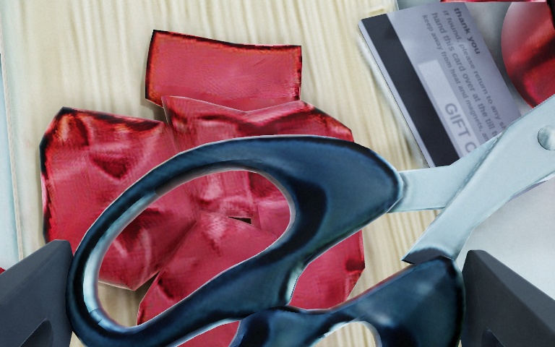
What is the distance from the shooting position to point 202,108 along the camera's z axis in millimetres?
197

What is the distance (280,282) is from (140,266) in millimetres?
95

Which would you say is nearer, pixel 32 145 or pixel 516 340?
pixel 516 340

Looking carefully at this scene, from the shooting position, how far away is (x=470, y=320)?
0.108 m

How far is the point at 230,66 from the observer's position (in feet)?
0.711

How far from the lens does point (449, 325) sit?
4.21 inches

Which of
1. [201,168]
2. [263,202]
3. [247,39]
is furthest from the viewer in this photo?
[247,39]

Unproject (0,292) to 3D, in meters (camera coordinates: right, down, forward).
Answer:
(-0.041, 0.017, 0.085)

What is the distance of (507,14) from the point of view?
242 millimetres

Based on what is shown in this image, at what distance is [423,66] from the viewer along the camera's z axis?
227mm

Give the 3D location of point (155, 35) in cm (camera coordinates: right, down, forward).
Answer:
(-4.6, -5.2, 21.9)

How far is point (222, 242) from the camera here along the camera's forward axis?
0.193m

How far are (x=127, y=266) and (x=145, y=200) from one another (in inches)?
3.30

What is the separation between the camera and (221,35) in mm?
224

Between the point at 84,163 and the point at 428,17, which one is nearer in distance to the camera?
the point at 84,163

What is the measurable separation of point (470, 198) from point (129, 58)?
151mm

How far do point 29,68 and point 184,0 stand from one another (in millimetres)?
65
